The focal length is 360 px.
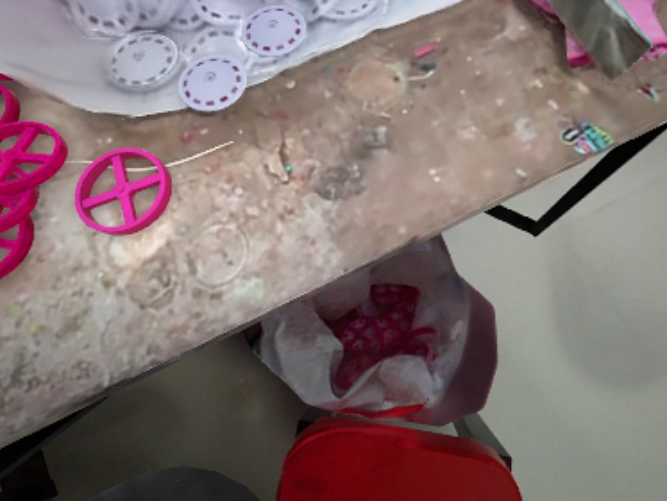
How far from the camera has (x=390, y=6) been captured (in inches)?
11.51

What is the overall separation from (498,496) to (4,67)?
1.899 ft

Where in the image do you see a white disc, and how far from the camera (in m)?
[195, 84], 0.282 m

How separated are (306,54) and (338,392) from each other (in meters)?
0.390

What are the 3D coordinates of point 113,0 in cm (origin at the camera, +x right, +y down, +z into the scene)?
(-16.5, -19.5, 29.9)

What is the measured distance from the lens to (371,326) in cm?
71.3

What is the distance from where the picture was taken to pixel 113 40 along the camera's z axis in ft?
1.043

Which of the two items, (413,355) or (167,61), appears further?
(413,355)

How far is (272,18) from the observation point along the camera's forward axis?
0.289m

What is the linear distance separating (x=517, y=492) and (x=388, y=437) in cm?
15.9

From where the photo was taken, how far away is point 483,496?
15.57 inches

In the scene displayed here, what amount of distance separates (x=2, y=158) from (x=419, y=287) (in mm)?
602

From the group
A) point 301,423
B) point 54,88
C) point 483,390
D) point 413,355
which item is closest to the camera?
point 54,88

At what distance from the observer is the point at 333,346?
0.630 m

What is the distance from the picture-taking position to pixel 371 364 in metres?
0.552

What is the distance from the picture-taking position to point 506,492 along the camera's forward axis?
15.44 inches

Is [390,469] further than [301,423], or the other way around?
[301,423]

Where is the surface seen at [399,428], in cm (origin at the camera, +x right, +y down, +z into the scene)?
(9.7, 23.5, 46.7)
